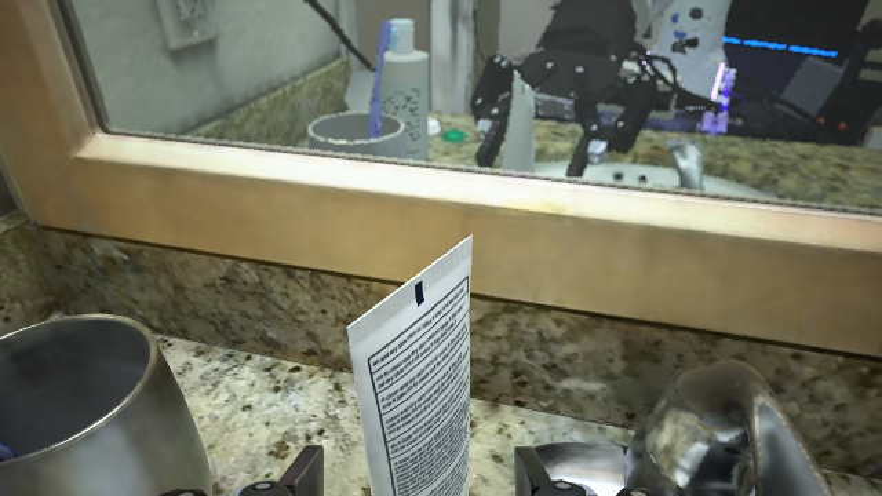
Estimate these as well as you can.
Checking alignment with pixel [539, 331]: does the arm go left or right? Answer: Right.
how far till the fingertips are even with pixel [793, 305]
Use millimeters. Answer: 52mm.
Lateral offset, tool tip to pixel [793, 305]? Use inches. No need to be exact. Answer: Right: 7in.
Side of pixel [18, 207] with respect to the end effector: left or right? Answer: Left.
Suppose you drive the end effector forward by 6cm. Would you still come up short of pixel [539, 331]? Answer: Yes.
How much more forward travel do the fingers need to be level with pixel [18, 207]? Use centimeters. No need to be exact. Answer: 19cm.
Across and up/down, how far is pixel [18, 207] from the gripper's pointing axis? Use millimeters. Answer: Left: 296mm, then up: 120mm.
